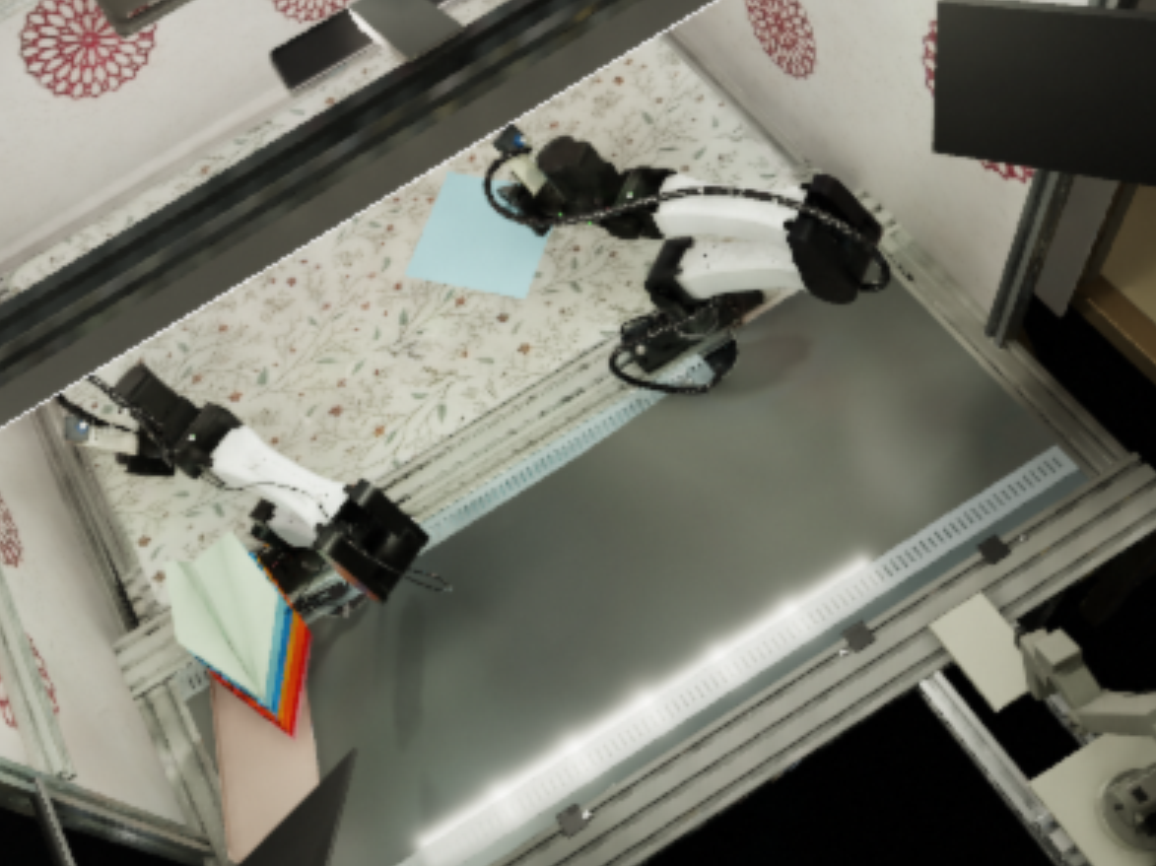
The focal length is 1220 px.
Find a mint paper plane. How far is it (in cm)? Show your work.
Position in the image: (199, 592)
Opposite edges: (183, 646), (274, 605)
Apparent span = √((274 - 183)² + (646 - 605)²) = 100 px
True span ≈ 12.4 cm
Distance from the camera = focal length · true span / apparent span = 1220 · 12.4 / 100 = 151.3 cm
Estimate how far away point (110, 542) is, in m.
1.782
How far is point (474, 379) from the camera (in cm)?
175.1
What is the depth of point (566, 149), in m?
1.489
